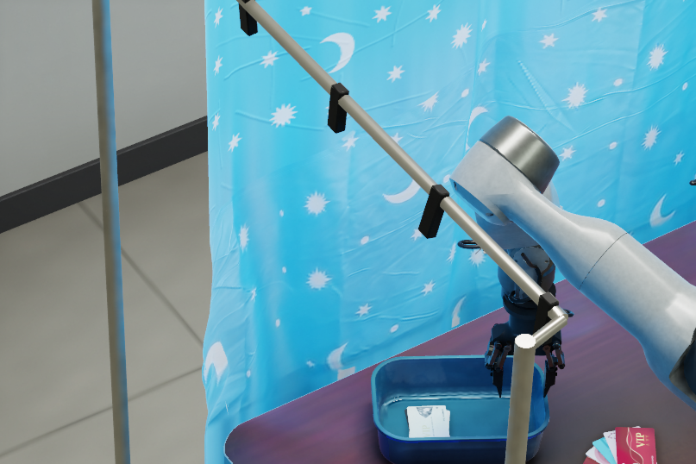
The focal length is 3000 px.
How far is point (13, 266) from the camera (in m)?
5.418
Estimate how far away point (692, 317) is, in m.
3.414
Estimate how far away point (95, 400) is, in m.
5.186
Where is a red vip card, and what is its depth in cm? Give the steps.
Position in the image: (632, 445)
Endpoints: (616, 451), (655, 449)
Size in the image = sqrt((655 - 616)^2 + (451 - 449)^2) = 39 px
Real size ≈ 5.4 cm
Distance from the camera = focal length * real size / size in the image = 3000 * 5.4 / 39 = 415.4 cm
